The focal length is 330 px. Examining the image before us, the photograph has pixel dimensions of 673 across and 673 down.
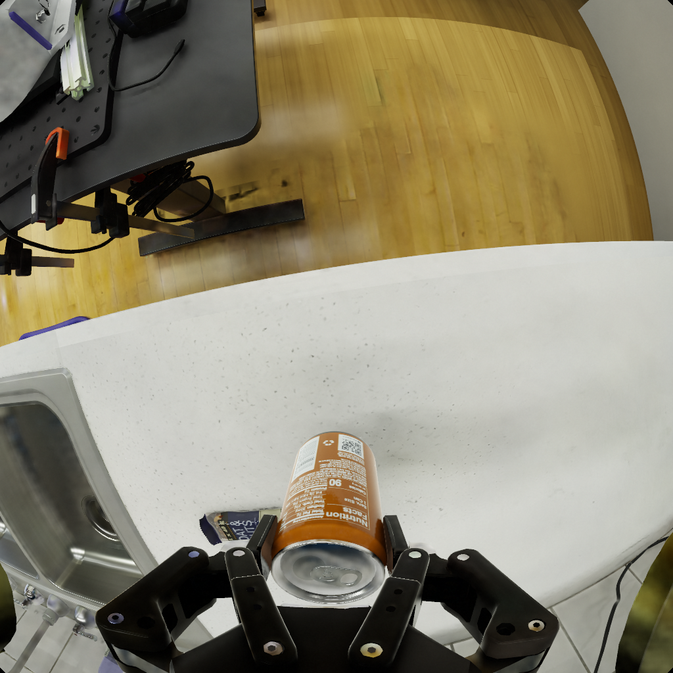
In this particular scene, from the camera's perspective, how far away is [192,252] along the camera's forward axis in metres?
1.071

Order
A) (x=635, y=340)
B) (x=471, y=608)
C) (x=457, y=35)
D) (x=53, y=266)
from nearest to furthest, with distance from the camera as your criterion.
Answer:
(x=471, y=608) → (x=635, y=340) → (x=53, y=266) → (x=457, y=35)

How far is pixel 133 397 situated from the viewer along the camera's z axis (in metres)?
0.270

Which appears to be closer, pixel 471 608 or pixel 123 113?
pixel 471 608

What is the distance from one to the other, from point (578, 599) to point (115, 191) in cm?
185.7

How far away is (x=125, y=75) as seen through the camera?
0.205 meters

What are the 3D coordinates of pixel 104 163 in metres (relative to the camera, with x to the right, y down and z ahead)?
(-0.220, -0.164, 0.223)

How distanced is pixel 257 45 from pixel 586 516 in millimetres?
1702

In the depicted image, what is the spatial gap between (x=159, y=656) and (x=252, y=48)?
15.44 inches

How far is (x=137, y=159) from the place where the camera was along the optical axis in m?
0.225

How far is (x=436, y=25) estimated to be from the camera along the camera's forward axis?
2.965 ft

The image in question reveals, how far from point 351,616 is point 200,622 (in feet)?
1.635

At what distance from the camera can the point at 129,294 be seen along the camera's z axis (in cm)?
109.0

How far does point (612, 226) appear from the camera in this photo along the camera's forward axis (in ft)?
3.518

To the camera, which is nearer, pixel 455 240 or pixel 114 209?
pixel 114 209

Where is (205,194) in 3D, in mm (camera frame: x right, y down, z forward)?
(-369, -401, 806)

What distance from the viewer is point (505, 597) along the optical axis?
0.233 ft
